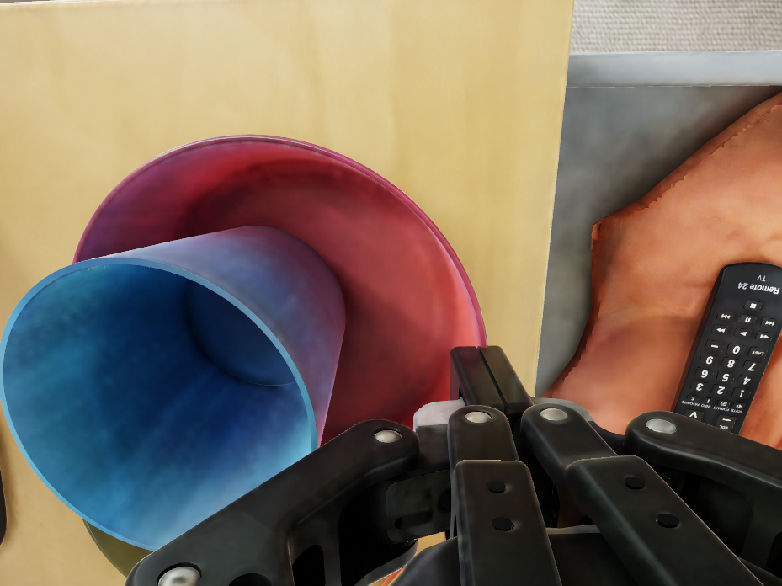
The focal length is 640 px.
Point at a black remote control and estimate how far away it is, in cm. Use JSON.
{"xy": [724, 387], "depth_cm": 46.0}
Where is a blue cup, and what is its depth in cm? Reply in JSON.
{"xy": [167, 431], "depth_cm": 19.6}
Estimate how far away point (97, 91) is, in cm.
24.5
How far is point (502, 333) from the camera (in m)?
0.265
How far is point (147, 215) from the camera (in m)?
0.185
